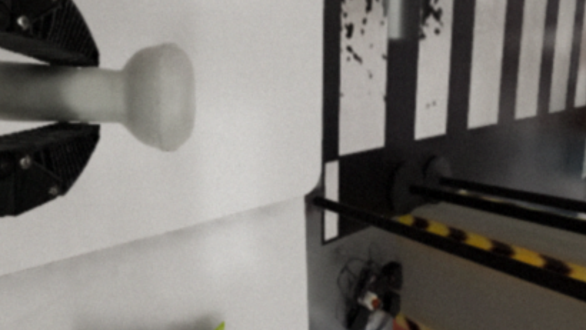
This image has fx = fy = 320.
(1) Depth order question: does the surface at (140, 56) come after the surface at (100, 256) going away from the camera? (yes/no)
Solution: No.
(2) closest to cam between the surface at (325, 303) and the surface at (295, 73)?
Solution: surface at (295, 73)
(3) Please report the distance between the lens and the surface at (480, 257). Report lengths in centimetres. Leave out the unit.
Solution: 121.8
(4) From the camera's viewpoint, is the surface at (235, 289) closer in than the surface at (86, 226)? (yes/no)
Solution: No.
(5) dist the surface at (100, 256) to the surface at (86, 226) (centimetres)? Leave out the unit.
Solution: 7.3
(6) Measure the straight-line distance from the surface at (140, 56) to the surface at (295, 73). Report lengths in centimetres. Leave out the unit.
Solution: 30.4
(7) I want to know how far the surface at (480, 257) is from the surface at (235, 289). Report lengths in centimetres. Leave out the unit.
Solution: 97.9
